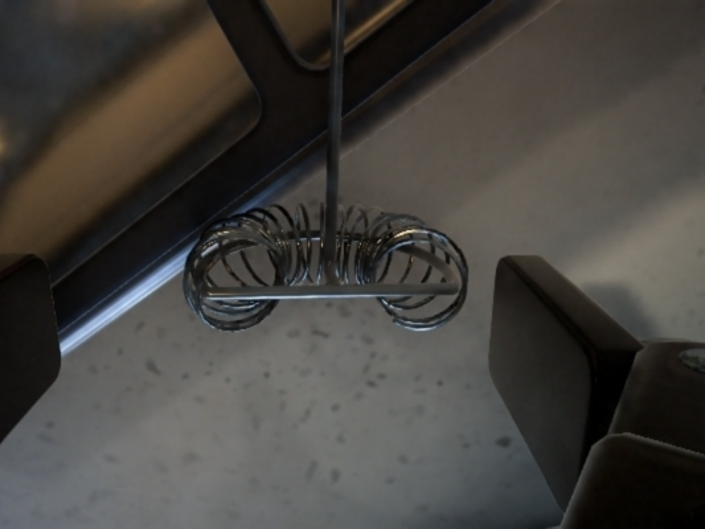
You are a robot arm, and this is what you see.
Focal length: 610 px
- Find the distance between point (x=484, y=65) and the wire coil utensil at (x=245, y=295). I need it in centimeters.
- My estimate is 8.6 cm.
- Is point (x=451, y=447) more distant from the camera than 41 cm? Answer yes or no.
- No.
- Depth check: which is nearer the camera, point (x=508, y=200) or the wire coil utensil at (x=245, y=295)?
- The wire coil utensil at (x=245, y=295).
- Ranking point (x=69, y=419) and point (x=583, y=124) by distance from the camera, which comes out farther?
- Point (x=69, y=419) is more distant.
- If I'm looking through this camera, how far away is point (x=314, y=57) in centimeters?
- That's 13.3 cm.
